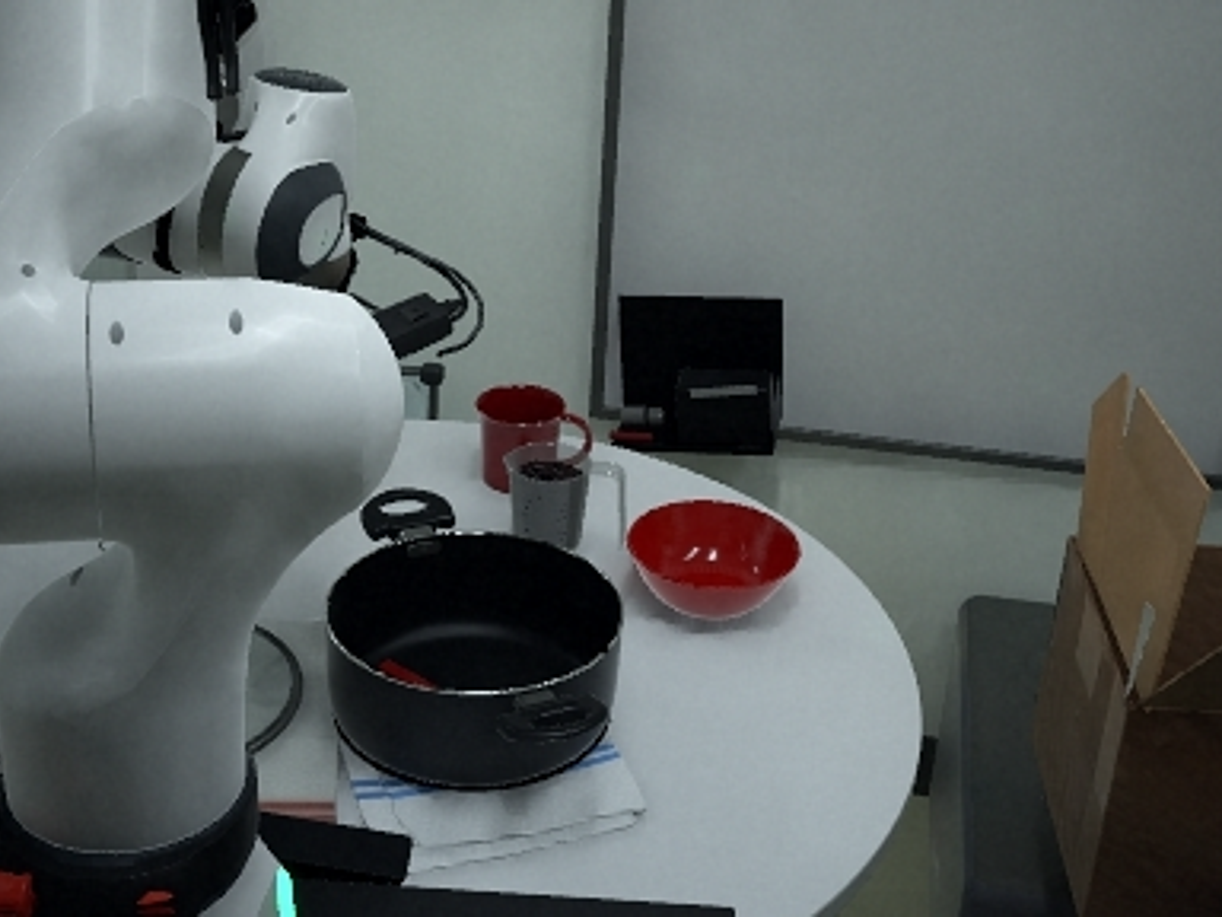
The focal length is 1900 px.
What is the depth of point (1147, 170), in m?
2.23
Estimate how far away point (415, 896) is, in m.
1.10
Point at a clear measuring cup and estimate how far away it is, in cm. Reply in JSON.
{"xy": [561, 507], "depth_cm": 178.3}
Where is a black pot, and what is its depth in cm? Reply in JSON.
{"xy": [485, 638], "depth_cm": 166.4}
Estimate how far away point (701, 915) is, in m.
1.09
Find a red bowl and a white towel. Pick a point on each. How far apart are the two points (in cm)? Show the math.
Red bowl: at (727, 571), depth ≈ 179.8 cm
White towel: at (577, 803), depth ≈ 147.7 cm
Offset across the image ≈ 21.2 cm
Depth offset = 179.8 - 147.7 = 32.1 cm
Total distance = √(offset across the image² + depth offset²) = √(21.2² + 32.1²) = 38.5 cm
